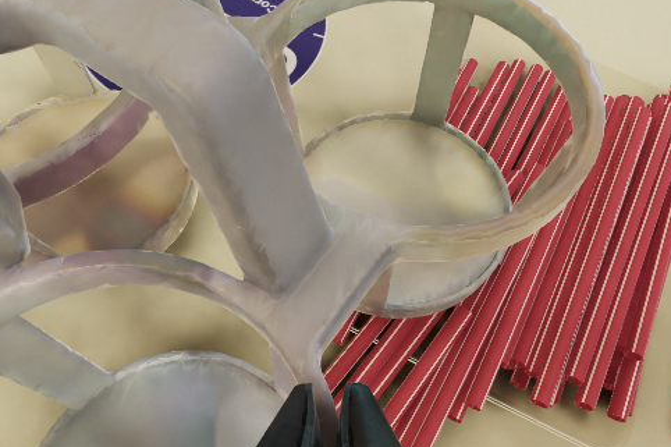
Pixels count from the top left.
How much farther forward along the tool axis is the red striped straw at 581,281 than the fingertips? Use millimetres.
82 millimetres.
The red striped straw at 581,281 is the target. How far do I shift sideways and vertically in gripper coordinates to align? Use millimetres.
Right 89 millimetres, then down 23 millimetres.
